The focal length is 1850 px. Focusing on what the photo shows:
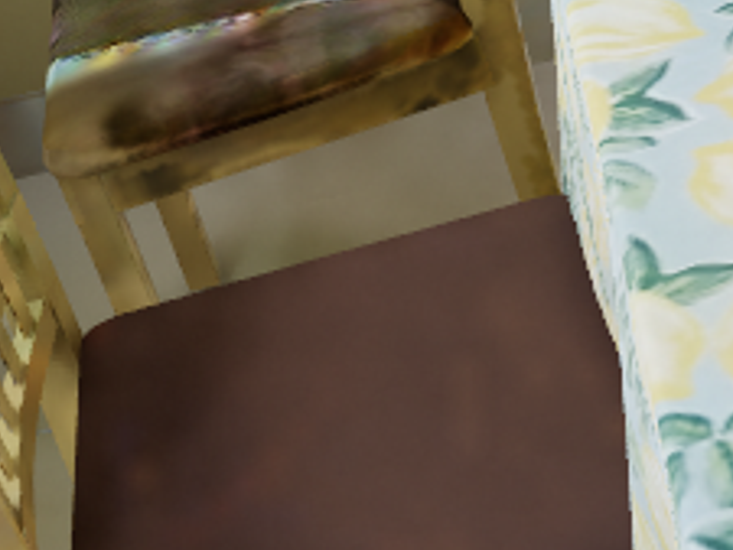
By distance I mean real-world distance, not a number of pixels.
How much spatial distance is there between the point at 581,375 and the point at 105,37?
0.72m

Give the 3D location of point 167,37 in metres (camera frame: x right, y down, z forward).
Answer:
(-0.183, -0.219, 1.700)

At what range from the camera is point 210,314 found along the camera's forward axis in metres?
1.34

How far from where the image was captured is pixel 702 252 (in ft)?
2.68

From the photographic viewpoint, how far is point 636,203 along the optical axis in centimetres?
85.5

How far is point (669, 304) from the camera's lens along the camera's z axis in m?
0.79

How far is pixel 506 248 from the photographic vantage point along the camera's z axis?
1323mm

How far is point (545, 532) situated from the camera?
1.09m

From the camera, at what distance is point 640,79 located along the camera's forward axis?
935 millimetres

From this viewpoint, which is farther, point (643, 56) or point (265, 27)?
point (265, 27)

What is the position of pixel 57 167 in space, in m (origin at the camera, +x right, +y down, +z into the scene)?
(-0.274, -0.095, 1.628)

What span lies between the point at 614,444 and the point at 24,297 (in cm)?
45.8

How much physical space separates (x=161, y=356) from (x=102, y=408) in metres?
0.06

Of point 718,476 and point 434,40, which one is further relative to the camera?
point 434,40

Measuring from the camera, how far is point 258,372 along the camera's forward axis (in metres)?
1.26

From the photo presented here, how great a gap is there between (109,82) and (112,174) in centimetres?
8.4

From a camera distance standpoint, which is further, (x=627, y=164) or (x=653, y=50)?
(x=653, y=50)
